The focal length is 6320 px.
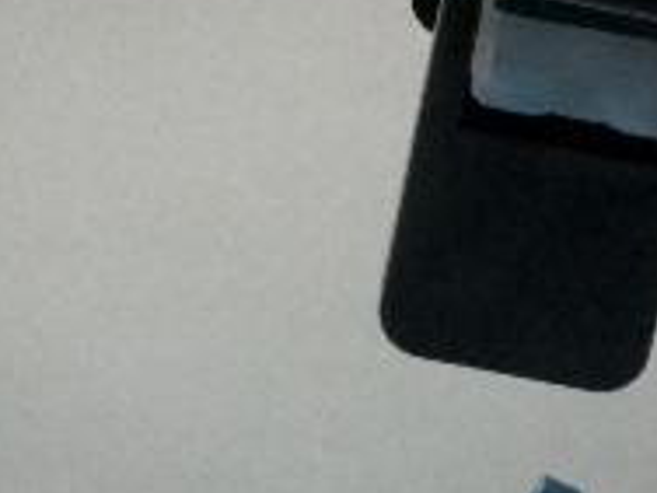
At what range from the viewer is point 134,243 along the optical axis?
867mm

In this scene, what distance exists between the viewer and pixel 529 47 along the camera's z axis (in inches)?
18.55

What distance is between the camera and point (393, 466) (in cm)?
81.7

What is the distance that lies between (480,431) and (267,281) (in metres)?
0.048

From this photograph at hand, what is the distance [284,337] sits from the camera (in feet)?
2.775

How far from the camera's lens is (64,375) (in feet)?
2.739

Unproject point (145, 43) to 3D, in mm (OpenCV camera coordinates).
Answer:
(-27, -30, 920)

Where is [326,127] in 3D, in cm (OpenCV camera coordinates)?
(0.0, -1.7, 89.9)

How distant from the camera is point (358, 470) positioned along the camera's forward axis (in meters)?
0.816

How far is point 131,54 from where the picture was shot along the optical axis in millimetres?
917

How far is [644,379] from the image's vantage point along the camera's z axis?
2.753ft

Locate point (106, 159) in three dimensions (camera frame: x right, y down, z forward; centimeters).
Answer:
(-3.1, -1.2, 88.9)

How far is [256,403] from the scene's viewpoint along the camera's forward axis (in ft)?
2.723
